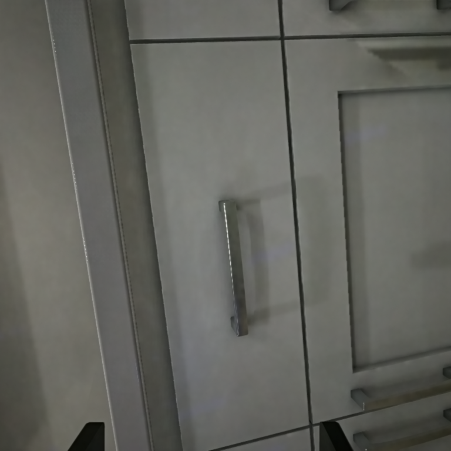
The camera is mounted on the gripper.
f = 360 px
Operator: Lateral offset, tool tip to the spot at pixel column 311, row 335?
Robot: Right by 11.3 centimetres.
Operator: How far off is the drawer @ column 229, row 128 from the hand's fingertips?
Robot: Approx. 31.1 centimetres.
Operator: How far is the spot at pixel column 138, row 13 from the fingertips, broken down into sideways, up-down and forward-back?
Robot: Left by 8.4 centimetres / up by 30.3 centimetres / forward by 20.9 centimetres.
Operator: how far sideways is the spot at pixel column 209, row 116 from the tool tip
Robot: Left by 1.2 centimetres.
